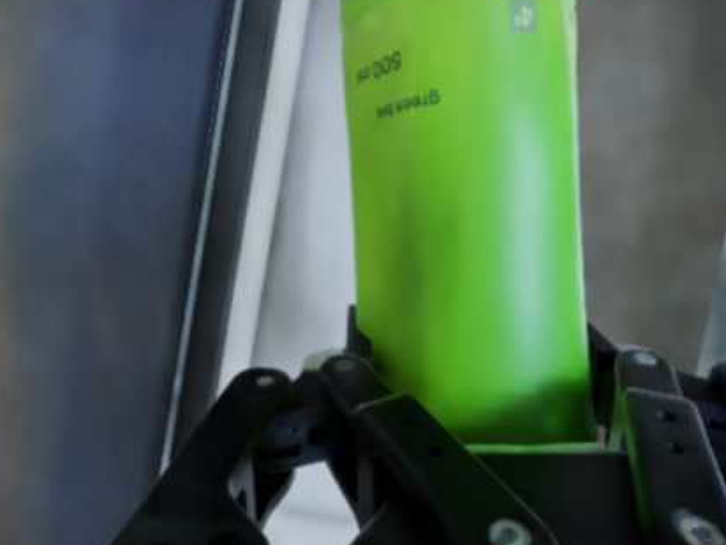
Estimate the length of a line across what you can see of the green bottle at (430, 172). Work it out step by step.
Actual size ≈ 5.7 cm
Edges: (350, 177), (577, 165)
Size in pixels = √((577 − 350)² + (177 − 165)²) = 227 px
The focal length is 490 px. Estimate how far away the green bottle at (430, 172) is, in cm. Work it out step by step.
Distance from the camera = focal length × actual size / size in pixels = 490 × 5.7 / 227 = 12.3 cm
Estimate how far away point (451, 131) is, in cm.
11.4
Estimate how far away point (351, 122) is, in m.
0.140
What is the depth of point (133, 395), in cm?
19.3
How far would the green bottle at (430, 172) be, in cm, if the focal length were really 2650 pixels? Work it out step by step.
Distance from the camera = focal length × actual size / size in pixels = 2650 × 5.7 / 227 = 66.5 cm
